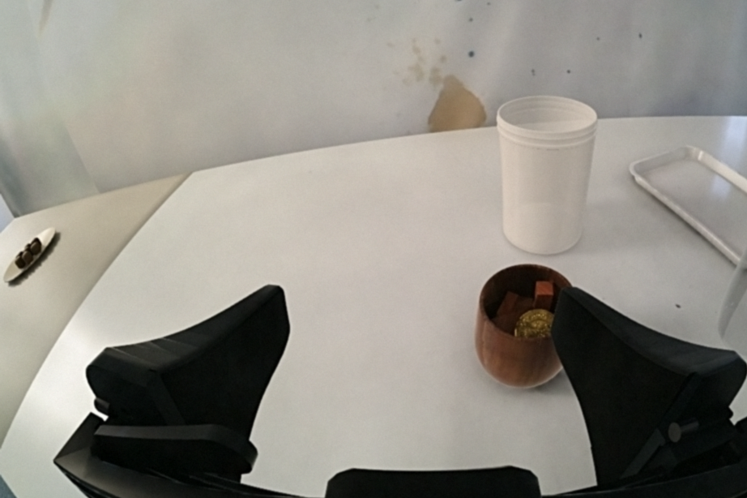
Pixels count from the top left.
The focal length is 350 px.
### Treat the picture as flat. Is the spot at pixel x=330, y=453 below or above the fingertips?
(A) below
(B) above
(A)

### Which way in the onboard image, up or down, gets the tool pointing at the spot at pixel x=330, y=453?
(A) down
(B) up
(A)

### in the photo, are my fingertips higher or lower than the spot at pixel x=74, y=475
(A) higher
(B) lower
(A)

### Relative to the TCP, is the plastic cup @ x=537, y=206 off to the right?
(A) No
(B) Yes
(B)

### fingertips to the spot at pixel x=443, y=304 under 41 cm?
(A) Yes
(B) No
(A)

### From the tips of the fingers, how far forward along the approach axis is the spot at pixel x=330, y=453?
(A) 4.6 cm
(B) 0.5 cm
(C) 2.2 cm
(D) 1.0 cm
(A)

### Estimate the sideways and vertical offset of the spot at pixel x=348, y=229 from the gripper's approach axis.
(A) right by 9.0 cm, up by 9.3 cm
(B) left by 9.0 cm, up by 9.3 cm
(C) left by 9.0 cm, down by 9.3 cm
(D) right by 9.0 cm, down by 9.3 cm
(C)

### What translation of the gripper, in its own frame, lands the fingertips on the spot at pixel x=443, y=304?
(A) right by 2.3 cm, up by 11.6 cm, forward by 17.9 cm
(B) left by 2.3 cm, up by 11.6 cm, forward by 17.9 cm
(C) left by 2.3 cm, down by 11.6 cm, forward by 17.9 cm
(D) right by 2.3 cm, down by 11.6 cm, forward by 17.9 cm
(D)

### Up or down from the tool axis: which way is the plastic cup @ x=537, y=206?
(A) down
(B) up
(A)

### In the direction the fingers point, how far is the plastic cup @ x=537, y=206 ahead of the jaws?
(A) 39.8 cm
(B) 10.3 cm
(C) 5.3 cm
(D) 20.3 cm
(D)

